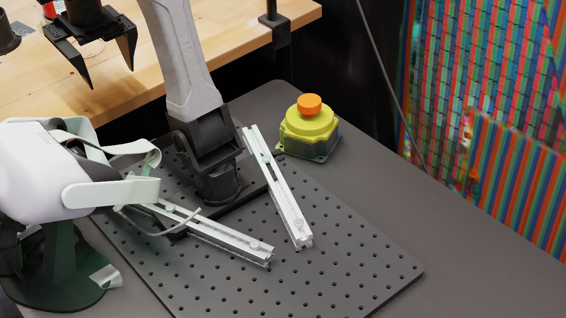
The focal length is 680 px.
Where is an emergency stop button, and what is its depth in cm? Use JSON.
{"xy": [300, 129], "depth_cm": 107.8}
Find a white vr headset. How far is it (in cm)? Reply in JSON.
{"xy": [59, 178], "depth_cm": 80.2}
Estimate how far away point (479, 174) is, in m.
1.711
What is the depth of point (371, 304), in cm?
88.3
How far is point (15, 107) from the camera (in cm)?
122.9
